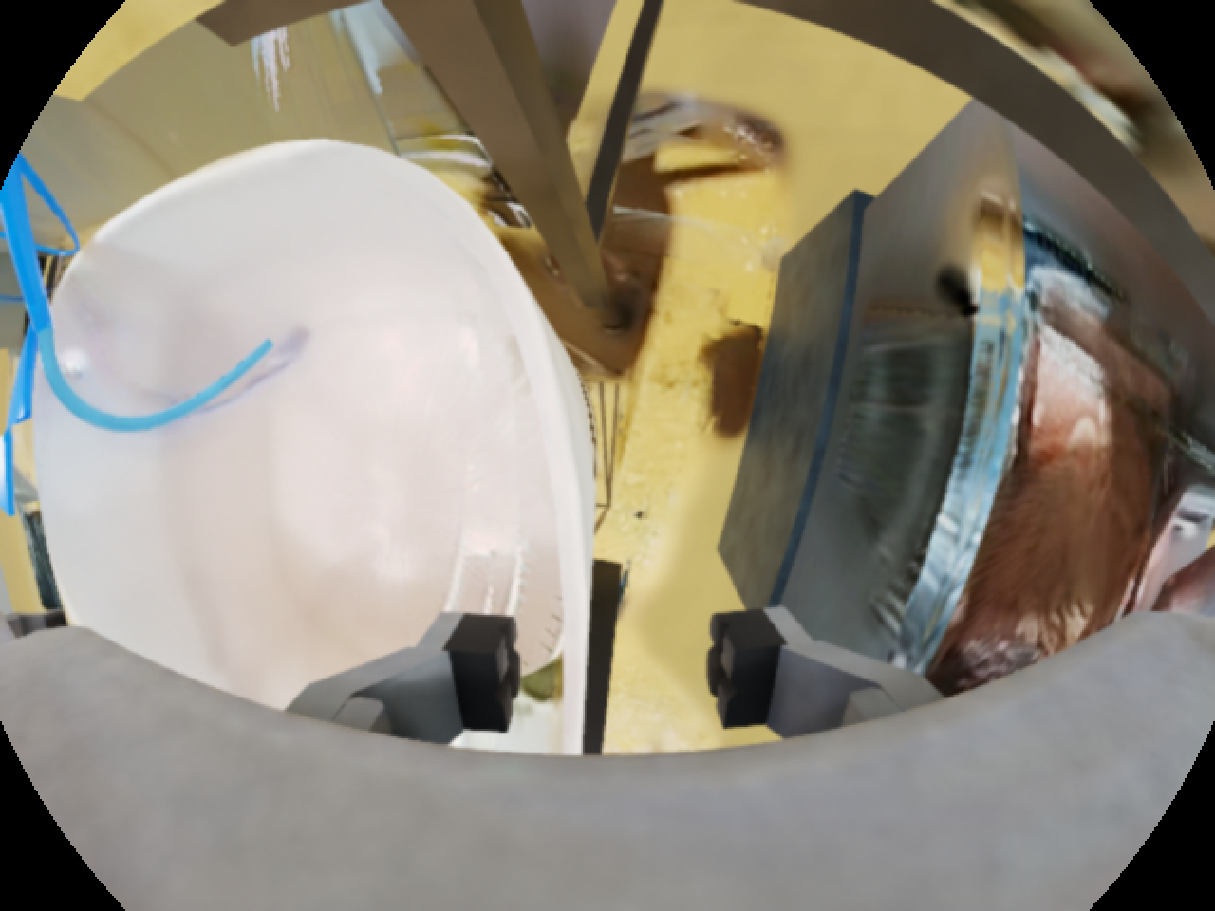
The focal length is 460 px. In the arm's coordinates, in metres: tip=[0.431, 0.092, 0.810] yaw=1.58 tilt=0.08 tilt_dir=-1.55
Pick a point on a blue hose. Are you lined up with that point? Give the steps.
Blue hose: pixel (101, 422)
Where the gripper would land: (635, 422)
Error right in the image ~ -0.224 m
Error up in the image ~ 0.050 m
Image right, in the arm's axes = (cos(yaw), sin(yaw)) = (cos(1.58), sin(1.58)) = (-0.009, 1.000)
Image up, in the arm's axes = (-sin(yaw), cos(yaw)) = (-1.000, -0.009)
Move = error right * image right + error up * image up = -0.224 * (-0.009, 1.000) + 0.050 * (-1.000, -0.009) = (-0.048, -0.224) m
Target = tip + move = (0.431, 0.092) + (-0.048, -0.224) = (0.383, -0.132) m
Distance to move = sqrt((-0.048)**2 + (-0.224)**2) = 0.229 m
Lined up (within 0.02 m)? 0.229 >= 0.02, so no
